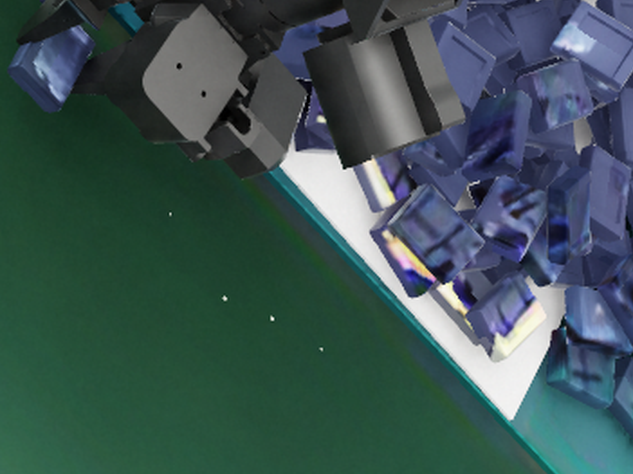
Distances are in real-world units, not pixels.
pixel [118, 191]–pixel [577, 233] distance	30 centimeters.
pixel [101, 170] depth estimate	208 centimeters.
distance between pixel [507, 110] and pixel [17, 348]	34 centimeters.
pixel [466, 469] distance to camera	225 centimeters.
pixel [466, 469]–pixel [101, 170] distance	30 centimeters.
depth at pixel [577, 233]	226 centimeters.
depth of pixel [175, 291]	211 centimeters.
